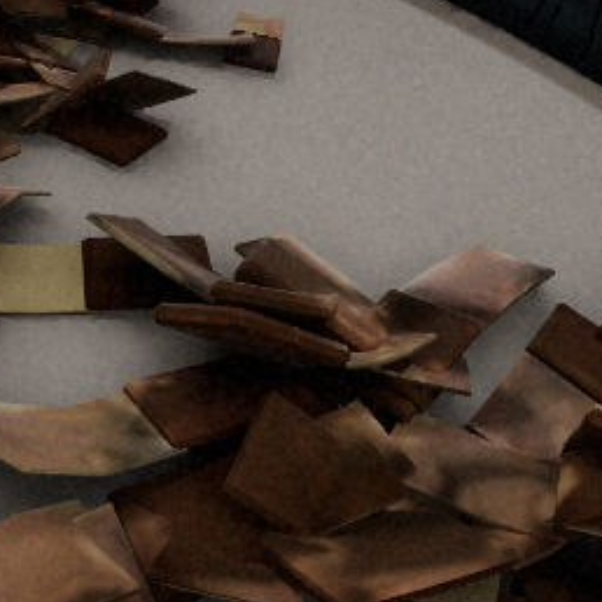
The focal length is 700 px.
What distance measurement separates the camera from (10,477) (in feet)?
0.279

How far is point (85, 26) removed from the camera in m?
0.182

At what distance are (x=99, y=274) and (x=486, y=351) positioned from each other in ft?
0.228

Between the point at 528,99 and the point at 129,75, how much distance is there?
14.2 centimetres

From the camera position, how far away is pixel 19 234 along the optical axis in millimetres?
118

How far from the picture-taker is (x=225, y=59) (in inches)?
7.15

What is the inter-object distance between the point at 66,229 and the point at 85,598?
0.240 ft

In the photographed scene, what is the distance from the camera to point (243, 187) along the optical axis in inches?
5.65

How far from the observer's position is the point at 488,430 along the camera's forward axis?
10.7cm

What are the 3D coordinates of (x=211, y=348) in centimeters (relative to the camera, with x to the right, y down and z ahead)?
(-1.4, 0.8, 11.0)

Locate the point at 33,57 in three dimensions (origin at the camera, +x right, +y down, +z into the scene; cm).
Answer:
(-6.1, -5.7, 14.6)

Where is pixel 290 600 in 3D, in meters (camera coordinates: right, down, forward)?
(-0.001, 0.031, 0.069)

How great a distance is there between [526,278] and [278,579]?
7.9cm

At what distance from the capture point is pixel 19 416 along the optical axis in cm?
8.7

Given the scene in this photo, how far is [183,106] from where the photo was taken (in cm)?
16.3

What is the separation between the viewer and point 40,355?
10.1 cm
